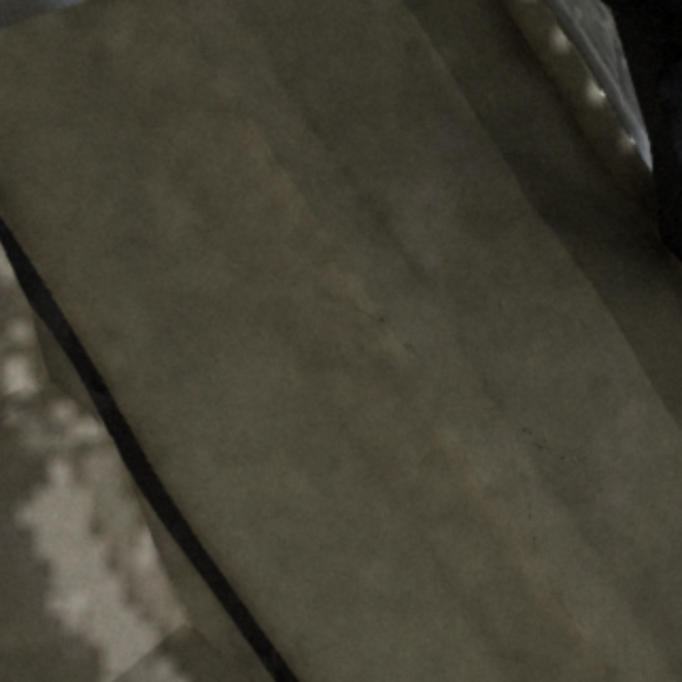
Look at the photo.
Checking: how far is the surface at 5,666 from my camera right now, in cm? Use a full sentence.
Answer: The estimated depth of the surface at 5,666 from the camera is 17.1 centimetres.
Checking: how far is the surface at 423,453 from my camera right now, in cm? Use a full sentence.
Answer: The estimated depth of the surface at 423,453 from the camera is 22.8 centimetres.
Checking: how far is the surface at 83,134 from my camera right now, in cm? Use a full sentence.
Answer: The estimated depth of the surface at 83,134 from the camera is 22.3 centimetres.
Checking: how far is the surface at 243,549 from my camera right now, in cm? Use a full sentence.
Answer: The estimated depth of the surface at 243,549 from the camera is 21.3 centimetres.
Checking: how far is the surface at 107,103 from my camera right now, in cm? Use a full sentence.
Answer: The estimated depth of the surface at 107,103 from the camera is 22.7 centimetres.
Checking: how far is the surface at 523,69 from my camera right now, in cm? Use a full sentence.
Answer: The estimated depth of the surface at 523,69 from the camera is 27.0 centimetres.
